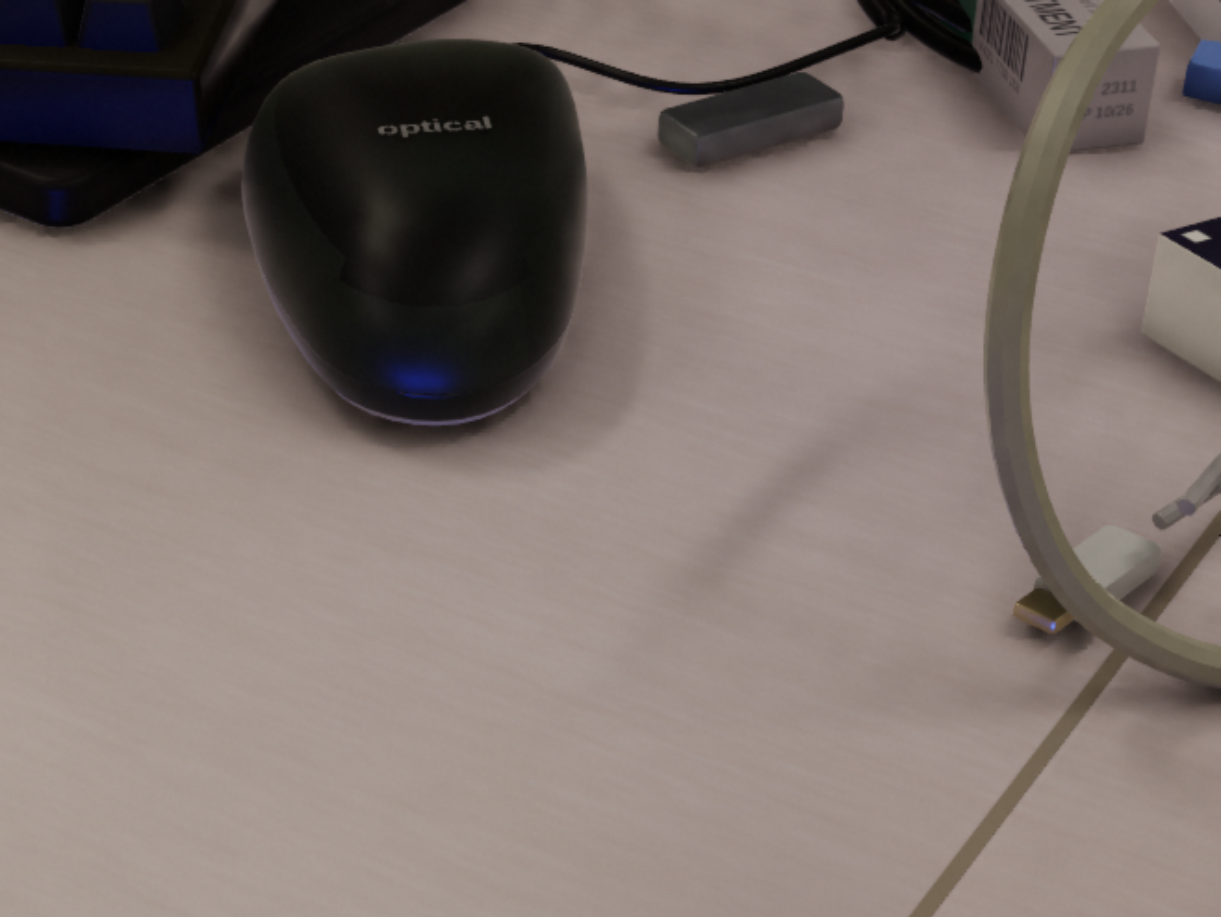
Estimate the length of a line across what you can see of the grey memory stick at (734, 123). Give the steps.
Physical size ≈ 3.8 cm
Edge pixels: (660, 144), (840, 94)
Size in pixels = √((840 - 660)² + (144 - 94)²) = 187 px
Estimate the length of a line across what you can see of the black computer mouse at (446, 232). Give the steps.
Physical size ≈ 6.2 cm
Edge pixels: (248, 232), (588, 232)
Size in pixels = 588 - 248 = 340 px
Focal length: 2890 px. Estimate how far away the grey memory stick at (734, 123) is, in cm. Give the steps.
Depth = focal length · physical size / size in pixels = 2890 · 3.8 / 187 = 58.7 cm
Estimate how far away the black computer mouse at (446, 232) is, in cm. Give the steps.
Depth = focal length · physical size / size in pixels = 2890 · 6.2 / 340 = 52.7 cm
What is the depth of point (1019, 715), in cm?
43.6
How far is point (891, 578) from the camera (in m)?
0.465
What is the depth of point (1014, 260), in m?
0.403
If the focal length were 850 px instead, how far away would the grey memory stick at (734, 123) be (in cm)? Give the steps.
Depth = focal length · physical size / size in pixels = 850 · 3.8 / 187 = 17.3 cm
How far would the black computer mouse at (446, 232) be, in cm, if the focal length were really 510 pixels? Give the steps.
Depth = focal length · physical size / size in pixels = 510 · 6.2 / 340 = 9.3 cm
